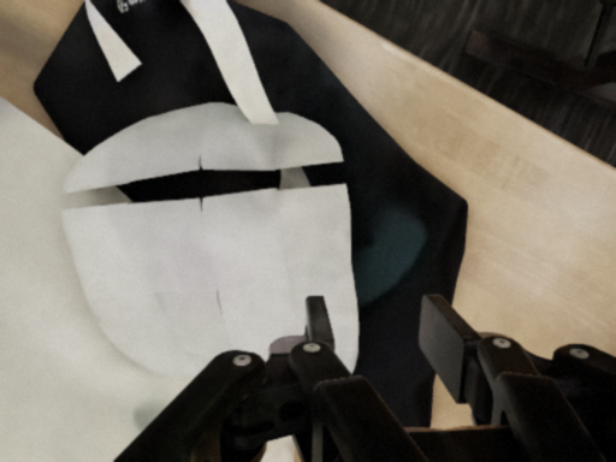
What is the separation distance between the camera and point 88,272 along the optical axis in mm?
301

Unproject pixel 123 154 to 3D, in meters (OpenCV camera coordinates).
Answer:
(-0.125, -0.052, 0.296)

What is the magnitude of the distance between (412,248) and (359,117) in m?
0.107

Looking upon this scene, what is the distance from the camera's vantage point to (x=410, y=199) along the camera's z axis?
33.1cm

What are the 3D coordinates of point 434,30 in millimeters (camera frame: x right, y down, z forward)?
(366, -578, 1260)

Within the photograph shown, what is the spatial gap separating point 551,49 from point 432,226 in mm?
1205

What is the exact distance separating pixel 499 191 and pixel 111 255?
290 mm

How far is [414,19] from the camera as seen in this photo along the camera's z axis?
49.57 inches

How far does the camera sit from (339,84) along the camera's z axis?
321 mm

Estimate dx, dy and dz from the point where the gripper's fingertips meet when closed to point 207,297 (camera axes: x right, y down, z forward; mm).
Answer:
(-93, 13, 132)

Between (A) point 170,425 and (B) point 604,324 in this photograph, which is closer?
(A) point 170,425

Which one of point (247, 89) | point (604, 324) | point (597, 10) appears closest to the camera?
point (247, 89)

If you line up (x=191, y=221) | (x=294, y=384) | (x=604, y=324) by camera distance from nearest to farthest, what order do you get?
(x=294, y=384) < (x=191, y=221) < (x=604, y=324)

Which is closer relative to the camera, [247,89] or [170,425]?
[170,425]

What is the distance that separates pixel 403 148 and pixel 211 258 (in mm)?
169

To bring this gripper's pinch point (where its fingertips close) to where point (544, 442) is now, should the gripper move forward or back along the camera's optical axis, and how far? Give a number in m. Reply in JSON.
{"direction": "back", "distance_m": 0.089}

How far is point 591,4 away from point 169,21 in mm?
1350

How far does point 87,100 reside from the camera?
0.335m

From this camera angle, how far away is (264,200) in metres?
0.277

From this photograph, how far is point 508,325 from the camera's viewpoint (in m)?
0.364

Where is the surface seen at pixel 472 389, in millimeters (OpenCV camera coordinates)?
(47, 45, 125)

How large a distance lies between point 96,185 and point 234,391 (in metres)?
0.232

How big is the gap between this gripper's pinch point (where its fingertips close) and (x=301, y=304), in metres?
0.146

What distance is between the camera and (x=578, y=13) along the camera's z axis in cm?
122.0

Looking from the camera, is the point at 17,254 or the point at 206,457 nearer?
the point at 206,457

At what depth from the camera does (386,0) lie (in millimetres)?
1255

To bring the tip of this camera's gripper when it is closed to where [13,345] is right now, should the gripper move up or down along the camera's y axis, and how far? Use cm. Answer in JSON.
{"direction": "down", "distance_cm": 5.8}
